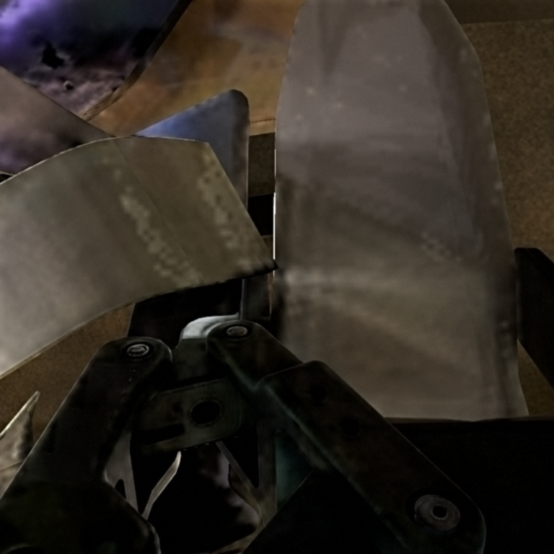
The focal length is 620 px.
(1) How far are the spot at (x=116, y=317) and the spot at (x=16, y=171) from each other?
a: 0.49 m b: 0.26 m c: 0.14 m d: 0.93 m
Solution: d
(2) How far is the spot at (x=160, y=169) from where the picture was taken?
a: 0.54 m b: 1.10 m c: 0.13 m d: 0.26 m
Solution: c
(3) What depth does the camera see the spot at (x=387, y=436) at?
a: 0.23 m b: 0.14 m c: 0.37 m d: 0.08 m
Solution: d
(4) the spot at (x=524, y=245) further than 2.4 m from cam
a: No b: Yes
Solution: a
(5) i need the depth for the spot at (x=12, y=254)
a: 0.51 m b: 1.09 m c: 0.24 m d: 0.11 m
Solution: d
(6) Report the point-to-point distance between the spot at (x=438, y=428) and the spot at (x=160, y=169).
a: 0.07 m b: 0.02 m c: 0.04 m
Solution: a
